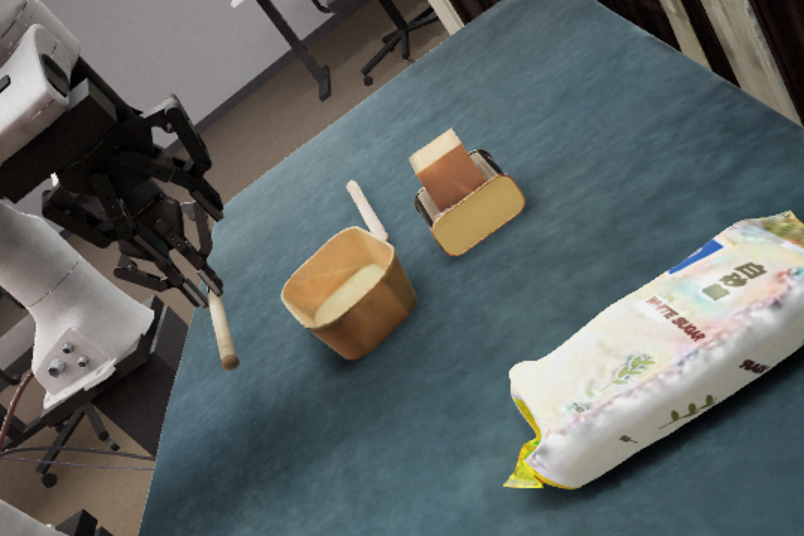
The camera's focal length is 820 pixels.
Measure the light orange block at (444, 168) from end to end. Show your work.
Real size ≈ 6.7 cm
Opposite edges: (428, 143), (463, 197)
Apparent size = √((463 − 428)² + (197 − 143)²) = 64 px
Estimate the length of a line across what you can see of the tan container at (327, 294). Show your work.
Real size ≈ 11.4 cm
Opposite edges: (311, 333), (395, 250)
Apparent size = √((395 − 311)² + (333 − 250)²) = 118 px
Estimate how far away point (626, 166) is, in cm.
74.4
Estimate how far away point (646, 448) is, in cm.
49.9
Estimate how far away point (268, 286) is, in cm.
109.4
